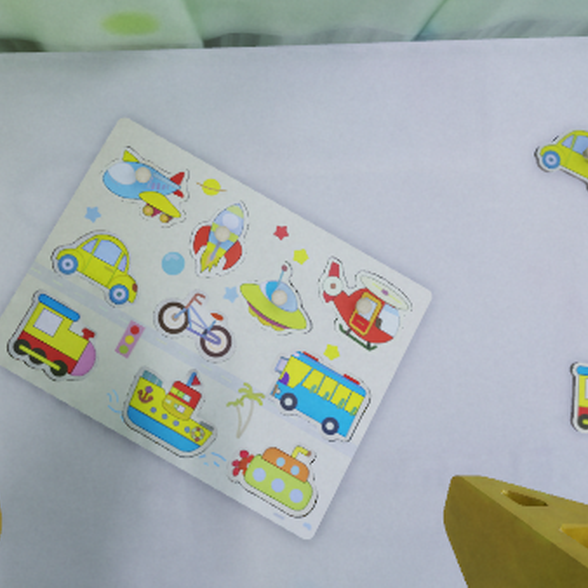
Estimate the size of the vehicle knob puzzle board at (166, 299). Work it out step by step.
Real size ≈ 29.8 cm
Edges: (50, 233), (372, 417)
Apparent size = √((372 − 50)² + (417 − 233)²) = 371 px
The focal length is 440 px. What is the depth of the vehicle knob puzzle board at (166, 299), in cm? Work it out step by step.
Depth = focal length × real size / apparent size = 440 × 29.8 / 371 = 35.3 cm
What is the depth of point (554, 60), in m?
0.392
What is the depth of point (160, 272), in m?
0.357
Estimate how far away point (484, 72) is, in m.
0.389
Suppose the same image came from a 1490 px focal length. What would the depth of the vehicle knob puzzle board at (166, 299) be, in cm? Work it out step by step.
Depth = focal length × real size / apparent size = 1490 × 29.8 / 371 = 119.7 cm
